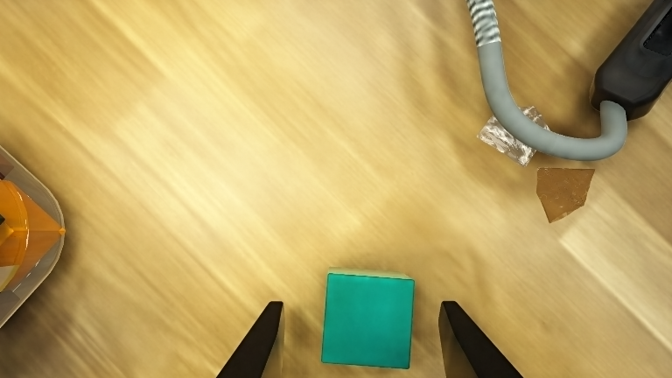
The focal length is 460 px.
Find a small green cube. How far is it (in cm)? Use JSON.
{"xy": [353, 306], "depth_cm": 13.1}
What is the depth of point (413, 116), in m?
0.163
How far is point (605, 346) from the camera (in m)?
0.156
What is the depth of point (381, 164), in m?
0.161
